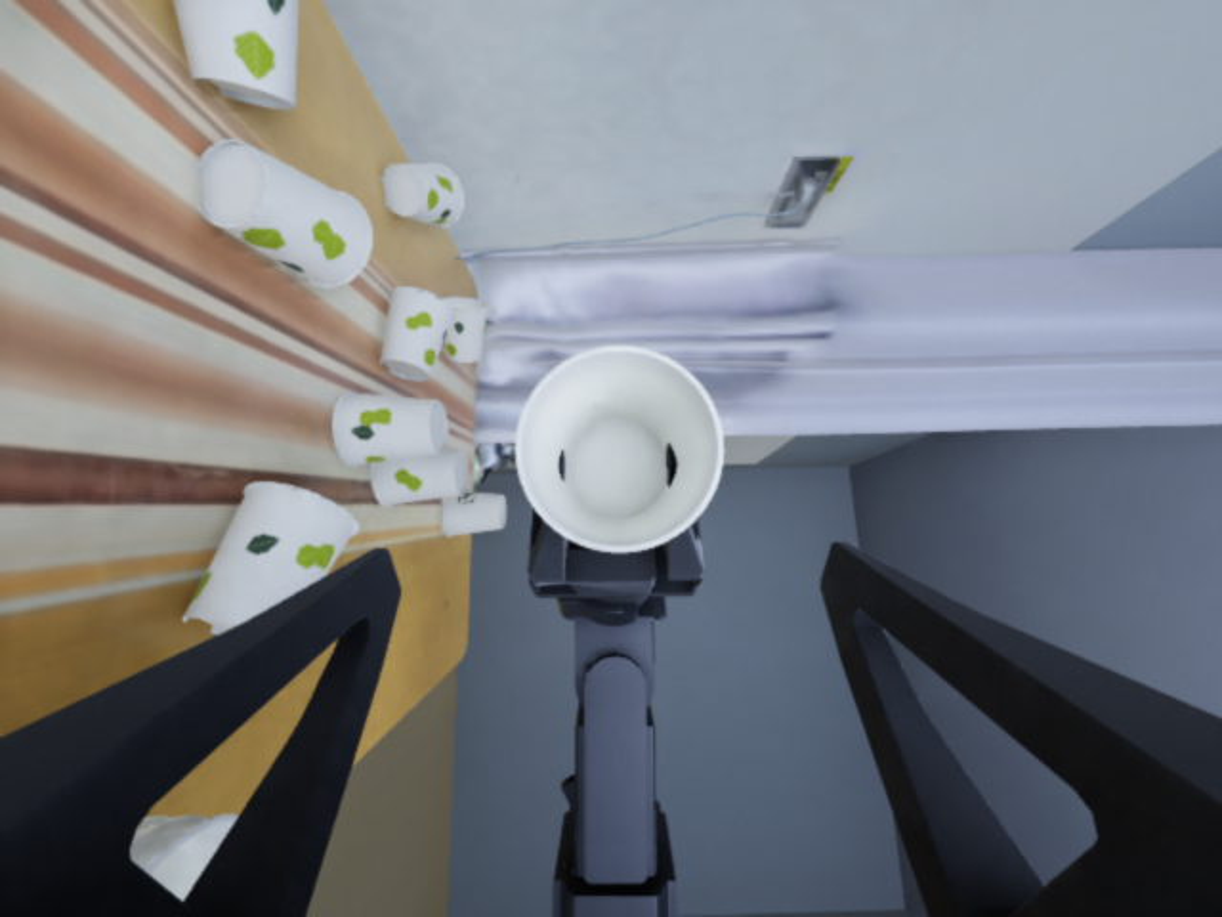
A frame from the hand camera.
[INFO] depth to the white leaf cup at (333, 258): 346 millimeters
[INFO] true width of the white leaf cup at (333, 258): 57 millimeters
